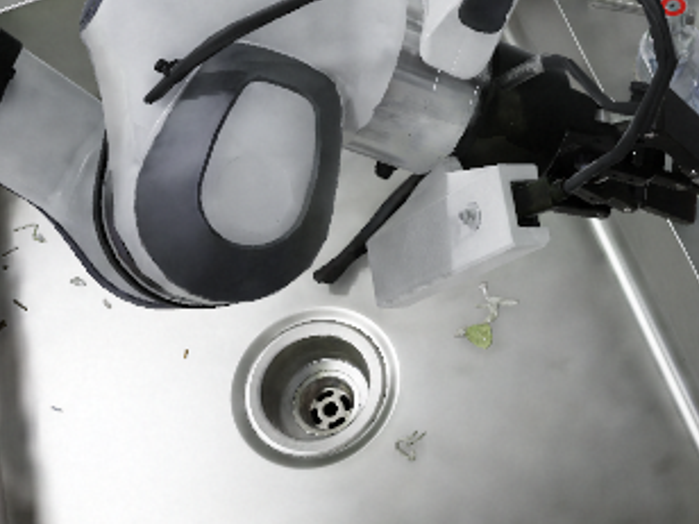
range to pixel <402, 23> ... 536 millimetres
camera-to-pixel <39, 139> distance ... 588 millimetres
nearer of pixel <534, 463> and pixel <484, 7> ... pixel <484, 7>
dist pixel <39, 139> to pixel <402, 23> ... 189 millimetres
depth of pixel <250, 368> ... 941 millimetres
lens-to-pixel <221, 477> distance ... 902 millimetres
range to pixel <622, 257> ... 898 millimetres
